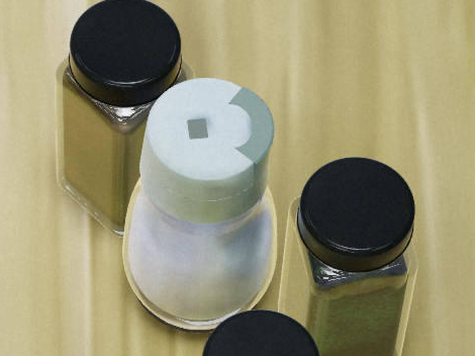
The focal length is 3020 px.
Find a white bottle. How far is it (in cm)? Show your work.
Location: (162, 259)
Edge pixels: (122, 252), (275, 262)
Apparent size = √((275 − 122)² + (262 − 252)²) = 153 px
Actual size ≈ 6.0 cm
Distance = focal length × actual size / apparent size = 3020 × 6.0 / 153 = 118.4 cm
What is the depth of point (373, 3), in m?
1.288
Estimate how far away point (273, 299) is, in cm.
121.4
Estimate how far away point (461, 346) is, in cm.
120.3
